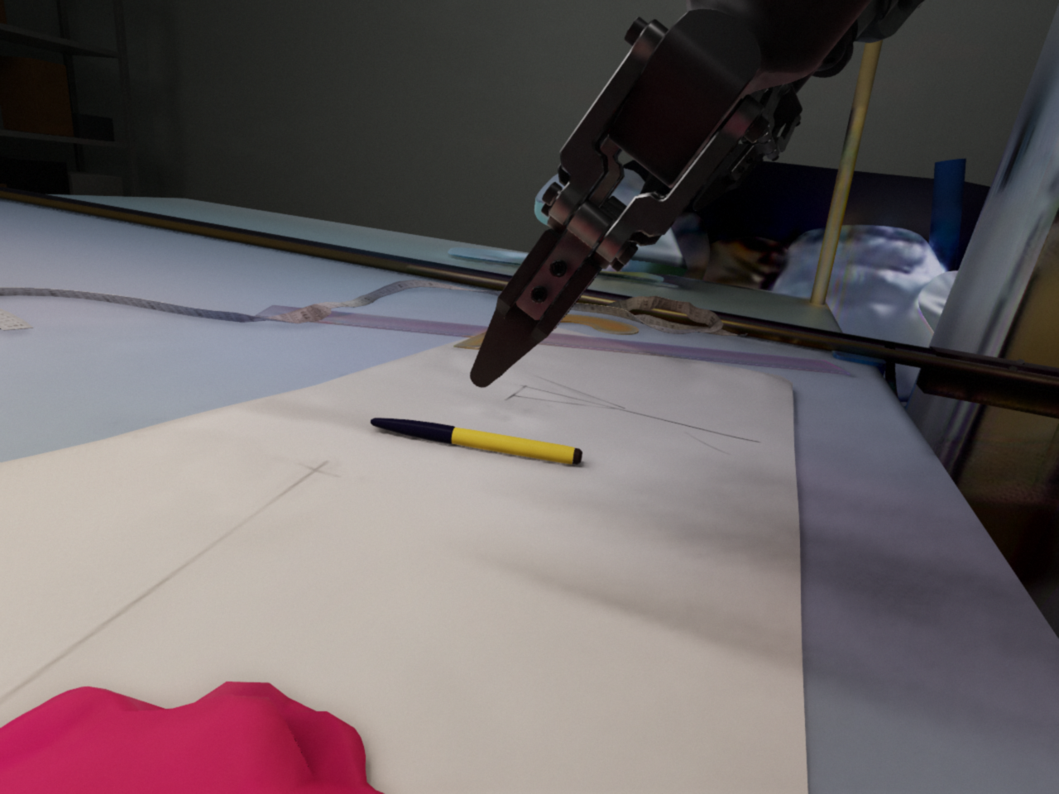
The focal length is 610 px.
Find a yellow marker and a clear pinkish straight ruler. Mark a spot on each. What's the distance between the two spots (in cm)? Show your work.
Yellow marker: pixel (479, 442), depth ≈ 35.9 cm
Clear pinkish straight ruler: pixel (702, 352), depth ≈ 66.4 cm
Difference across the image ≈ 23.1 cm
Depth difference = 66.4 − 35.9 = 30.5 cm
Total distance = √(difference across the image² + depth difference²) = √(23.1² + 30.5²) = 38.3 cm
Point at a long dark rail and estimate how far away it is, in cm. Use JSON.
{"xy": [1025, 389], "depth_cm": 73.1}
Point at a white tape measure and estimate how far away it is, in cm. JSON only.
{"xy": [323, 308], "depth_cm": 62.7}
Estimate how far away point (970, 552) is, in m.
0.318
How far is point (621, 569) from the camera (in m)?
0.264
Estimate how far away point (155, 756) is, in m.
0.145
